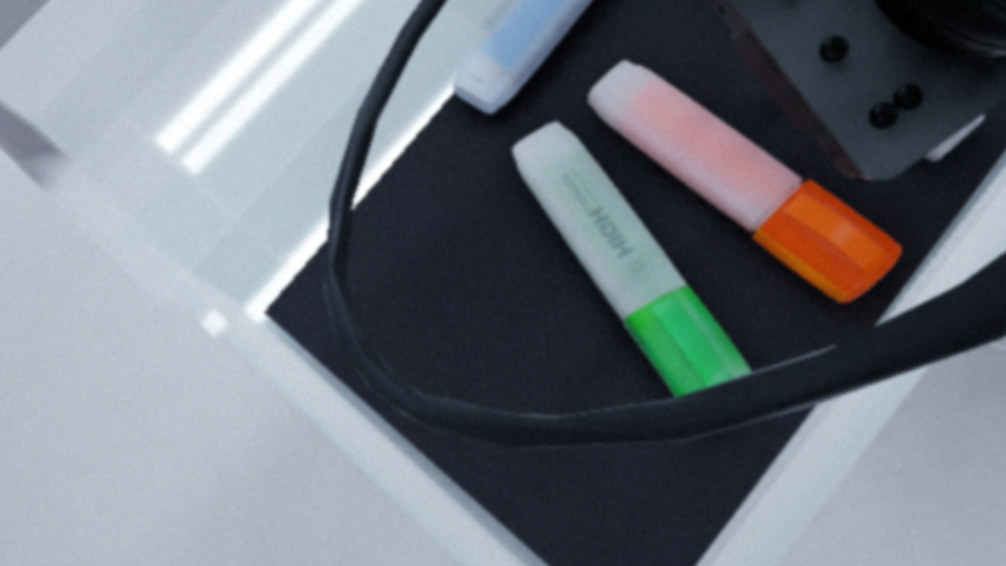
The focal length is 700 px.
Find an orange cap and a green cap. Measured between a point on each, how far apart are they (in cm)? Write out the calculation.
Orange cap: pixel (851, 239), depth ≈ 22.0 cm
Green cap: pixel (661, 326), depth ≈ 22.9 cm
Difference across the image ≈ 6.3 cm
Depth difference = 22.9 − 22.0 = 0.9 cm
Straight-line distance = √(difference across the image² + depth difference²) = √(6.3² + 0.9²) = 6.4 cm
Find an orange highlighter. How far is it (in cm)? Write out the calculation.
Location: (655, 101)
Edges: (601, 78), (778, 207)
Span in pixels = √((778 − 601)² + (207 − 78)²) = 219 px
Real span ≈ 7.9 cm
Distance = focal length × real span ÷ span in pixels = 700 × 7.9 ÷ 219 = 25.3 cm
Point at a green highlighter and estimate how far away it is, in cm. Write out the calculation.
Location: (628, 263)
Edges: (564, 240), (622, 198)
Span in pixels = √((622 − 564)² + (240 − 198)²) = 72 px
Real span ≈ 2.5 cm
Distance = focal length × real span ÷ span in pixels = 700 × 2.5 ÷ 72 = 24.3 cm
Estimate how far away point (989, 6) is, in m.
0.13
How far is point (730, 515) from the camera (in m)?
0.22
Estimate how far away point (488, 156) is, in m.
0.28
